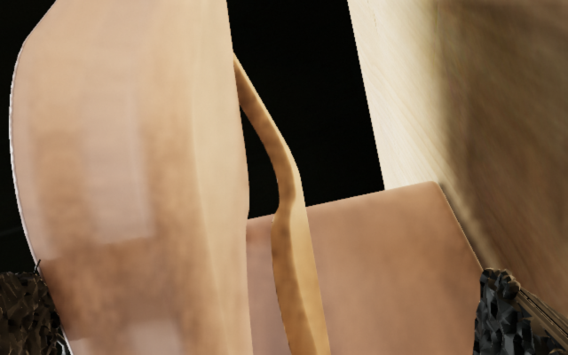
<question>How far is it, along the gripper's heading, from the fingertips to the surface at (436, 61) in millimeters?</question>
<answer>182 mm</answer>
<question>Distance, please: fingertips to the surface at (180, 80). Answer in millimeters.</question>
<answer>38 mm</answer>
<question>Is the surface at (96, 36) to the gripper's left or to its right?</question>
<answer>Left</answer>
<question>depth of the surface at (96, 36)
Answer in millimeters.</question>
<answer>106 mm</answer>
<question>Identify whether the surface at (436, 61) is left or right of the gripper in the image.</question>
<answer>Right</answer>
